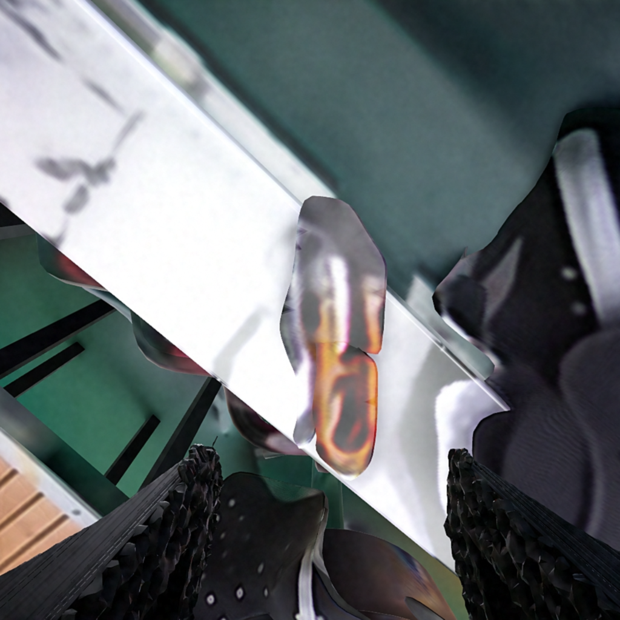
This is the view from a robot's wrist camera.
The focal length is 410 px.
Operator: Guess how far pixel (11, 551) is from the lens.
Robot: 45.2 centimetres
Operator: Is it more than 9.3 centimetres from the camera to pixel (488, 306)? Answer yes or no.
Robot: Yes
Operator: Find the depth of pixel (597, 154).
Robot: 14.1 centimetres
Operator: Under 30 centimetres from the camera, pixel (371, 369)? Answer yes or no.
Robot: Yes
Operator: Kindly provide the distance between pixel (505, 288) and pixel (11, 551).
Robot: 56.6 centimetres
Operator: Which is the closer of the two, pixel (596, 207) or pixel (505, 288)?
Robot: Pixel (596, 207)
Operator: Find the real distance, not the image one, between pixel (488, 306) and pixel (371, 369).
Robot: 5.4 centimetres
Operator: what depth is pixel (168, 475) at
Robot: 7.9 centimetres
